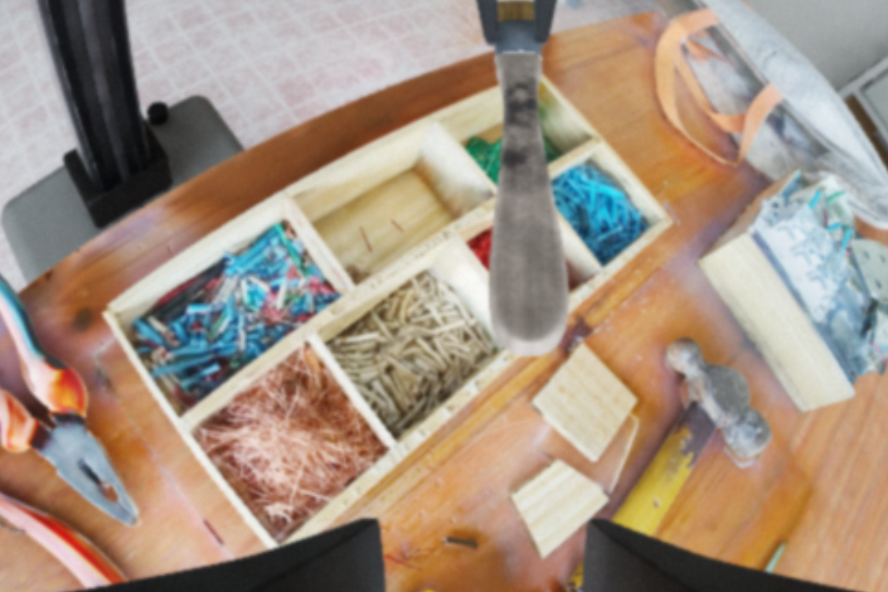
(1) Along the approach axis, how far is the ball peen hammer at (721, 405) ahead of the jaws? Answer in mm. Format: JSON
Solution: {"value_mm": 259}
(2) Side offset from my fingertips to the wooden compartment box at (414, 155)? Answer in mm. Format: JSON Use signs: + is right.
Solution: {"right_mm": -45}
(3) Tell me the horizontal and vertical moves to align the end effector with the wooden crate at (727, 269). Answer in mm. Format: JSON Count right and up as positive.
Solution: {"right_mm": 187, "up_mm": 28}
